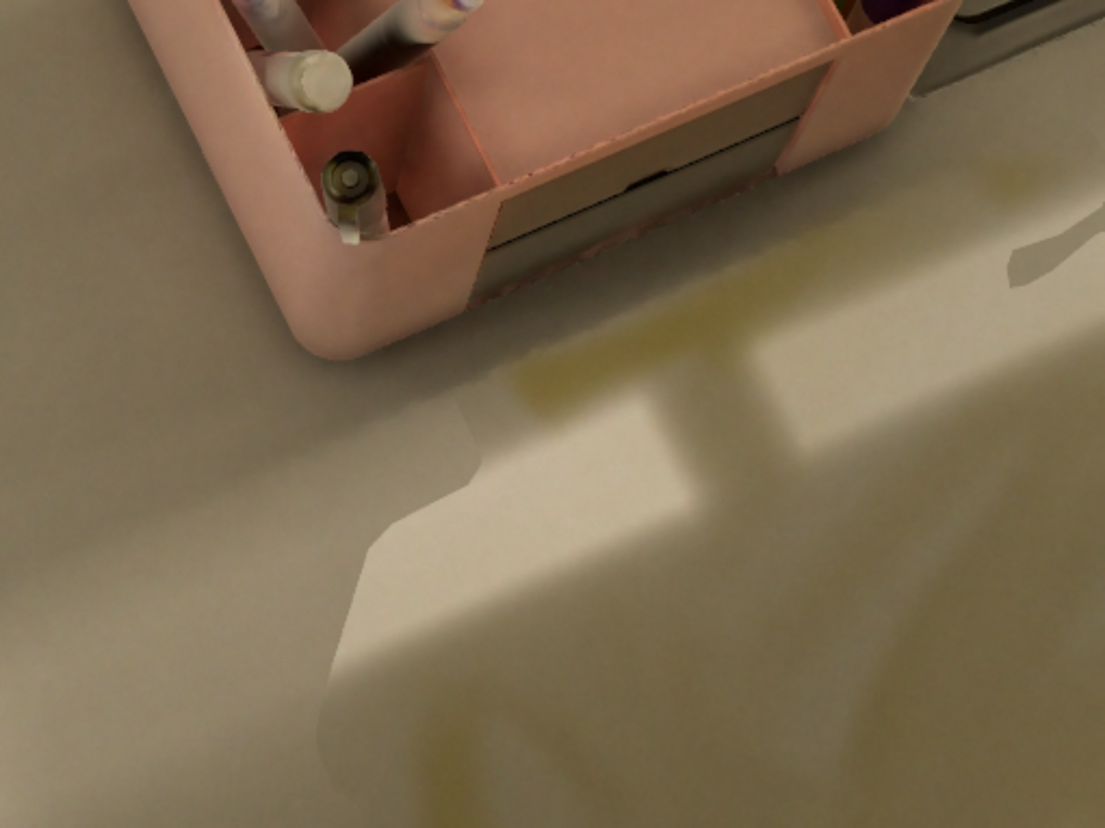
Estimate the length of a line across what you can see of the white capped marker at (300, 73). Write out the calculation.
Physical size ~ 1.5 cm
Edges: (300, 52), (300, 110)
Size in pixels = 110 - 52 = 58 px
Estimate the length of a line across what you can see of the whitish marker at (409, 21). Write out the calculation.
Physical size ~ 1.5 cm
Edges: (396, 4), (430, 49)
Size in pixels = sqrt((430 - 396)**2 + (49 - 4)**2) = 56 px
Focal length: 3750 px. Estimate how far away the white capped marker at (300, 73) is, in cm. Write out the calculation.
Distance from the camera = focal length * physical size / size in pixels = 3750 * 1.5 / 58 = 97.0 cm
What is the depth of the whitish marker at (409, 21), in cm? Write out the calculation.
Distance from the camera = focal length * physical size / size in pixels = 3750 * 1.5 / 56 = 100.4 cm
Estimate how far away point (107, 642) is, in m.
1.016
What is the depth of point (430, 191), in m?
1.028
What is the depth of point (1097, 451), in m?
1.062
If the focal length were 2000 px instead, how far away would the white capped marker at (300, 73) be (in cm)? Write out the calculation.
Distance from the camera = focal length * physical size / size in pixels = 2000 * 1.5 / 58 = 51.7 cm
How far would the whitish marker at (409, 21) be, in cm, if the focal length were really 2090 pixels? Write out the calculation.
Distance from the camera = focal length * physical size / size in pixels = 2090 * 1.5 / 56 = 56.0 cm
